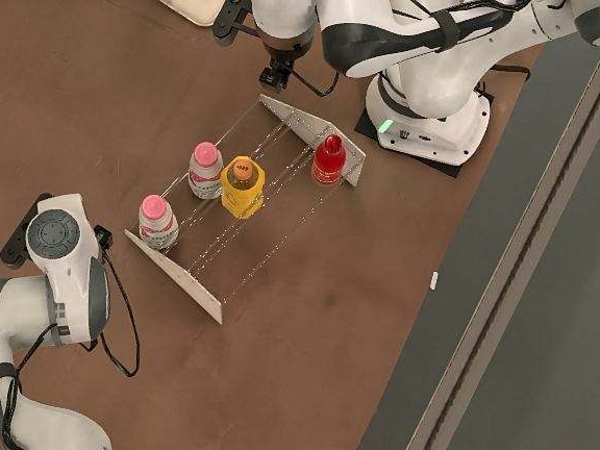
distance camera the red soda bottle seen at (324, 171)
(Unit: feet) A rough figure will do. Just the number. 7
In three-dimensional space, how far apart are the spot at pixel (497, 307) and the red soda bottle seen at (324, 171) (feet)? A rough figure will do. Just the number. 3
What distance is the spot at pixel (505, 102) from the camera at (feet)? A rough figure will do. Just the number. 9
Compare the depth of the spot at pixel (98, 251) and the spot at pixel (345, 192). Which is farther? spot at pixel (345, 192)
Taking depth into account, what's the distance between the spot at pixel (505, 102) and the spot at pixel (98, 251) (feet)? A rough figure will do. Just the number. 3
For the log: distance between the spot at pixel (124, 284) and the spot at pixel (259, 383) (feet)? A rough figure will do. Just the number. 1
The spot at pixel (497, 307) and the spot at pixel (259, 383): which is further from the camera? spot at pixel (259, 383)
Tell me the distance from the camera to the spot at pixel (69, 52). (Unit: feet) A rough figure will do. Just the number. 9
